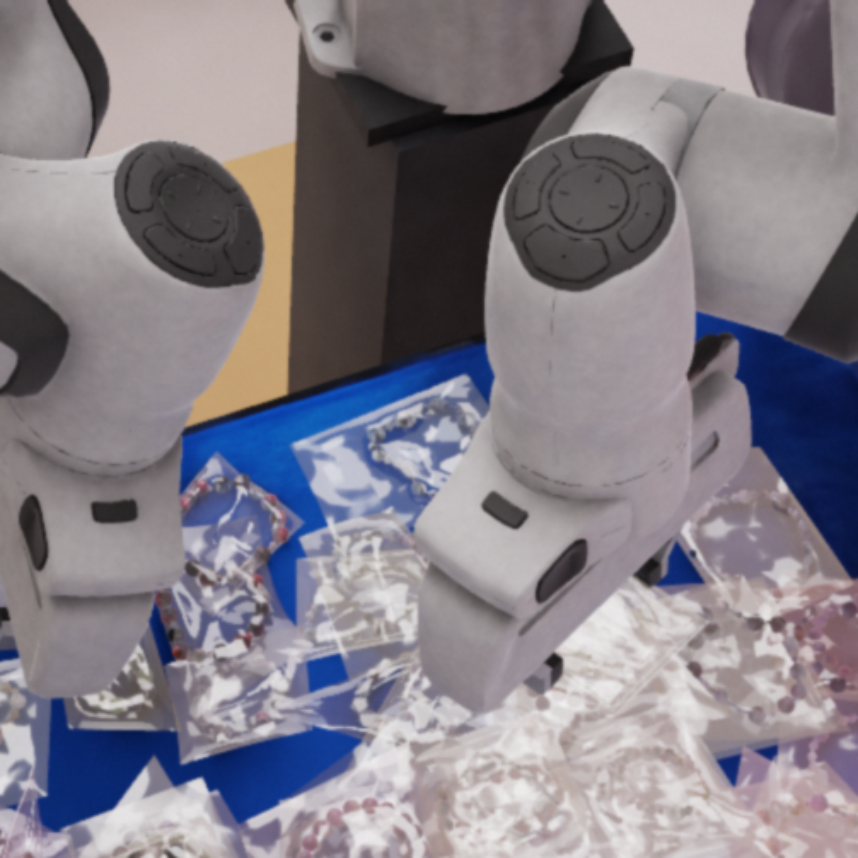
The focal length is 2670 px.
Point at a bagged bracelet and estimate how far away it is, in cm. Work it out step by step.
Pixel: (500, 768)
Edge pixels: (454, 815), (567, 762)
Span in the image = √((567 − 454)² + (815 − 762)²) = 125 px
Physical span ≈ 6.1 cm
Depth = focal length × physical span ÷ span in the image = 2670 × 6.1 ÷ 125 = 130.3 cm
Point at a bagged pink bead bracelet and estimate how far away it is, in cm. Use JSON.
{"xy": [379, 834], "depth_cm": 126.5}
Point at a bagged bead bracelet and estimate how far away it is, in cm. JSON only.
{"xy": [794, 824], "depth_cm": 127.4}
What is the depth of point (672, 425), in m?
1.139
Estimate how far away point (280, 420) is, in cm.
142.3
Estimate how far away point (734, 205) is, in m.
1.114
